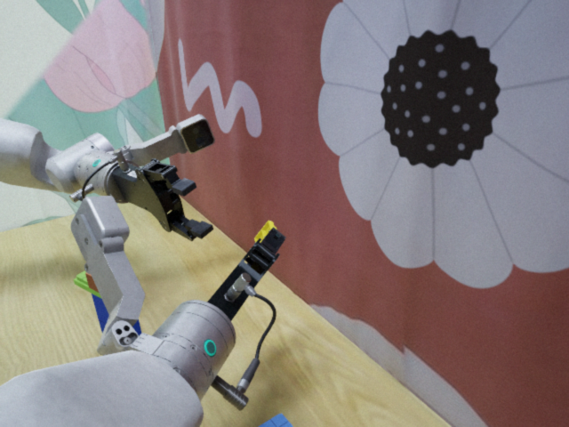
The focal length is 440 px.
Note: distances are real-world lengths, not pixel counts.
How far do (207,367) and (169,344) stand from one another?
0.104 ft

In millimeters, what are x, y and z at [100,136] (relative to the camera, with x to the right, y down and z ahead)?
(-267, -111, 643)

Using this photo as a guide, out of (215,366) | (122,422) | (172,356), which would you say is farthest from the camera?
(215,366)

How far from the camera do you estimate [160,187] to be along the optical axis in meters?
0.51

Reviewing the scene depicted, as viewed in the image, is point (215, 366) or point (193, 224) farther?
point (193, 224)

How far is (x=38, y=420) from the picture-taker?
152 millimetres

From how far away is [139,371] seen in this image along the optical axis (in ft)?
0.79

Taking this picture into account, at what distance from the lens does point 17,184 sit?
2.115ft

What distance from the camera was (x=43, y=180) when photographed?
64.7 cm

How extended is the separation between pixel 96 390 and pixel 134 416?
0.066ft

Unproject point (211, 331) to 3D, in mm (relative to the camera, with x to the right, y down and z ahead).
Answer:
(-54, 87, 328)

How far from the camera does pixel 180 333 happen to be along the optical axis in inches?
12.41

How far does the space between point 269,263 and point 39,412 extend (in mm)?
263

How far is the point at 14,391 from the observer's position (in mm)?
158

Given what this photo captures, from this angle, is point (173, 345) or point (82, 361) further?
point (173, 345)

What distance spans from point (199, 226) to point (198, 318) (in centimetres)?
18.4

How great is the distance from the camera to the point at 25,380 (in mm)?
166

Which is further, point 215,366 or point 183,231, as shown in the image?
point 183,231

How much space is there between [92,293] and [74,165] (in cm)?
21.0

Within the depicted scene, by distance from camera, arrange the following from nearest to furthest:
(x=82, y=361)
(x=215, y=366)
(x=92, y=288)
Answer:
(x=82, y=361)
(x=215, y=366)
(x=92, y=288)

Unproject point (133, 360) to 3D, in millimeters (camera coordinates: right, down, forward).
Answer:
(-84, 82, 248)

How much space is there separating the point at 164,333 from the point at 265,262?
12.2 centimetres

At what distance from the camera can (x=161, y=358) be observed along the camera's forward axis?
0.29 metres
